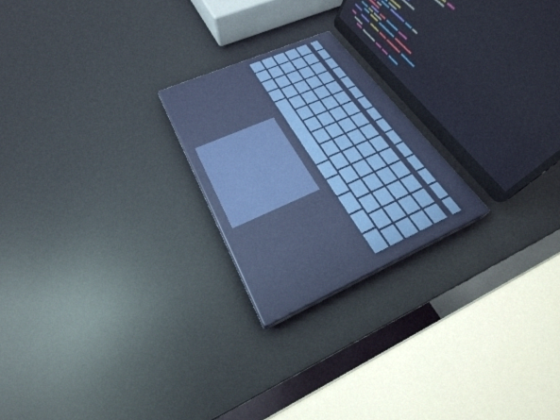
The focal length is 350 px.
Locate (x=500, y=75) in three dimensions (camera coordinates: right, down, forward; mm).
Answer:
(193, -118, 305)

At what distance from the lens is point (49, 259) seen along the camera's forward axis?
343mm

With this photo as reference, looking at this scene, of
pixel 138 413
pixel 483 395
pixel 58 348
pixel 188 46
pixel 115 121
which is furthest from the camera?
pixel 188 46

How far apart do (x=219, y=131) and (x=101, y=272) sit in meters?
0.188

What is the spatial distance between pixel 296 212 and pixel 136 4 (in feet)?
1.465

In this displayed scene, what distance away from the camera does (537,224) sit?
347 millimetres

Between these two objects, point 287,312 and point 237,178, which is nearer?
point 287,312

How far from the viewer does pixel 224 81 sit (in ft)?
1.392

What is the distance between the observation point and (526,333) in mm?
183

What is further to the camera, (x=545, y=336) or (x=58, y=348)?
(x=58, y=348)

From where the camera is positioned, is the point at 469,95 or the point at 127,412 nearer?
the point at 127,412

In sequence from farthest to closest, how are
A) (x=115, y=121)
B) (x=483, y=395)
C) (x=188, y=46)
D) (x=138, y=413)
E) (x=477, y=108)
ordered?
(x=188, y=46)
(x=115, y=121)
(x=477, y=108)
(x=138, y=413)
(x=483, y=395)

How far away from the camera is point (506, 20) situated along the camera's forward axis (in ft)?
0.958

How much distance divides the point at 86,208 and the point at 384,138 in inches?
12.91

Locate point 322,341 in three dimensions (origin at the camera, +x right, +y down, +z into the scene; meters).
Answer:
(0.036, 0.112, 0.302)

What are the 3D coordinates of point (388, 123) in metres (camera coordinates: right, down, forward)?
(0.121, -0.097, 0.387)

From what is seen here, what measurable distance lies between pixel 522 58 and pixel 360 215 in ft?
0.611

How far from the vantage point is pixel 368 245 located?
1.053 feet

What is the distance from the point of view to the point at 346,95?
1.333 feet

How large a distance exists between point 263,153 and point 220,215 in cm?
8.4

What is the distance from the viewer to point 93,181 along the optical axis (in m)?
0.383

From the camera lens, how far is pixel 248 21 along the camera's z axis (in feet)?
1.531

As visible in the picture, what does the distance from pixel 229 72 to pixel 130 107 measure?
5.15 inches
